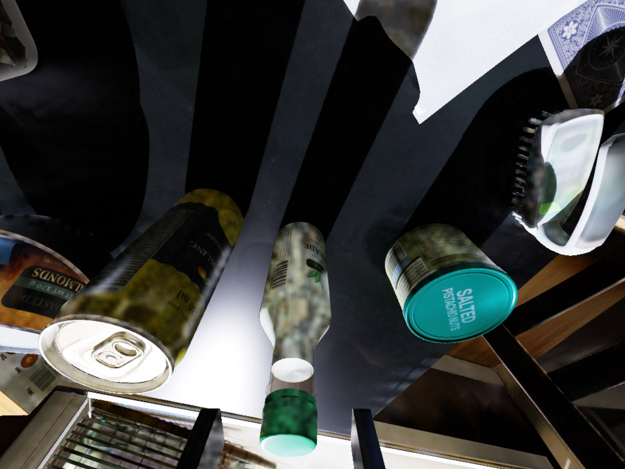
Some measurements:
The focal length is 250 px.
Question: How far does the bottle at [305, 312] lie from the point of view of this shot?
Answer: I'd estimate 0.149 m.

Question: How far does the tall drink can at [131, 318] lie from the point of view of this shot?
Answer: I'd estimate 0.102 m.

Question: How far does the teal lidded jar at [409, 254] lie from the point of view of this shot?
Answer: I'd estimate 0.223 m.

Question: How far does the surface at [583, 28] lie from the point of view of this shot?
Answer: I'd estimate 0.164 m.

